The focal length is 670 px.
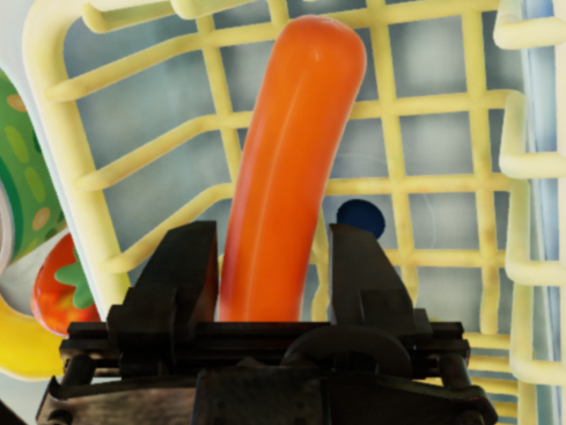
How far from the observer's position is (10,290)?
0.30 m

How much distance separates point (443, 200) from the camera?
205 mm

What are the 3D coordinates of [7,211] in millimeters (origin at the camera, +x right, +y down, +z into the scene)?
(-82, 0, 199)

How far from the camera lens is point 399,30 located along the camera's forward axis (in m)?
0.19

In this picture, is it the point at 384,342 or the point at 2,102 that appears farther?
the point at 2,102

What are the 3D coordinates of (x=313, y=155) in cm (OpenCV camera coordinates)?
(0.8, -1.5, 17.7)

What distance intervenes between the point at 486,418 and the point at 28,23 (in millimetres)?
140

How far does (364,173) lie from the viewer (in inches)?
8.33

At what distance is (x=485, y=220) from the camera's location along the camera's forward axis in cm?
19.2

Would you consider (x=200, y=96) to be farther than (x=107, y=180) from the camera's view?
Yes

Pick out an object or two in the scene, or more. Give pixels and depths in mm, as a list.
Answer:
- toy sausage (287, 121): 173 mm

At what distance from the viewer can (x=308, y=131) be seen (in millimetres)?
173

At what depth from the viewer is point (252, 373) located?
143mm

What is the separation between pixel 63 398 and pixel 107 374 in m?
0.02

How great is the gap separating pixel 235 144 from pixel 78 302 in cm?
7.8

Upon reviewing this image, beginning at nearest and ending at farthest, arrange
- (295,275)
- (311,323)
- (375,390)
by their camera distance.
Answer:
1. (375,390)
2. (311,323)
3. (295,275)

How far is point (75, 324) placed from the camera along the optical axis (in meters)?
0.17

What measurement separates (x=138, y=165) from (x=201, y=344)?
5.4 cm
